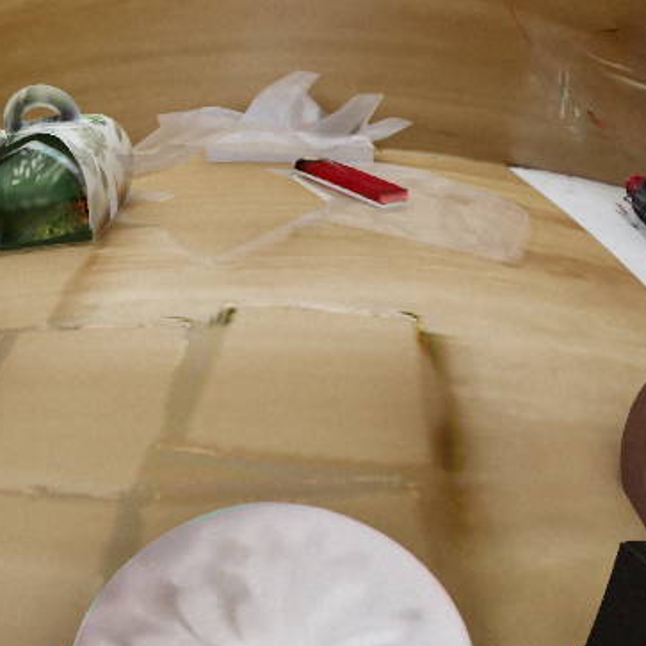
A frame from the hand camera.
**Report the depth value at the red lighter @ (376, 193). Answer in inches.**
I'd estimate 10.1 in.

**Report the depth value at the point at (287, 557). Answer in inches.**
I'd estimate 3.0 in.

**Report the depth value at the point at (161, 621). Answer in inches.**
I'd estimate 2.5 in.

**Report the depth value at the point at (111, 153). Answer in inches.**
I'd estimate 9.0 in.

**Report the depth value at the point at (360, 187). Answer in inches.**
I'd estimate 10.4 in.

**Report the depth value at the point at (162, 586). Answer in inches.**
I'd estimate 2.7 in.

